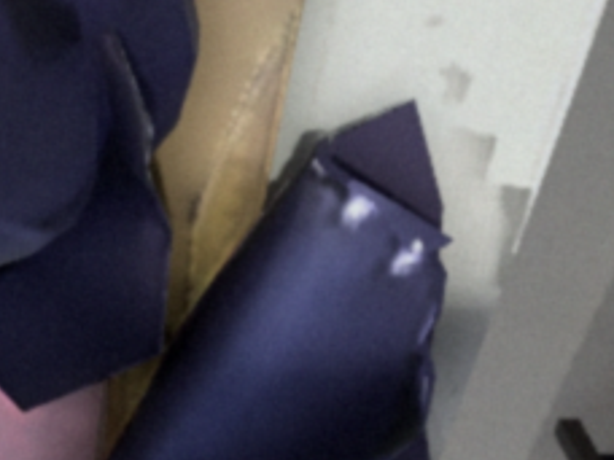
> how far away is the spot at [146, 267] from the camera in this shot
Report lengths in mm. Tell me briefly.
From where the picture was taken, the spot at [146, 267] is about 118 mm away.
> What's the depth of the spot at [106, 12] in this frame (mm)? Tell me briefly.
Seen from the camera, the spot at [106, 12] lies at a depth of 91 mm.
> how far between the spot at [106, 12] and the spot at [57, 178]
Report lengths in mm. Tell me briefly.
Measured in 3D, the distance from the spot at [106, 12] to the spot at [57, 178] is 27 mm.
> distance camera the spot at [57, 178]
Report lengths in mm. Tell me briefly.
The depth of the spot at [57, 178] is 99 mm.
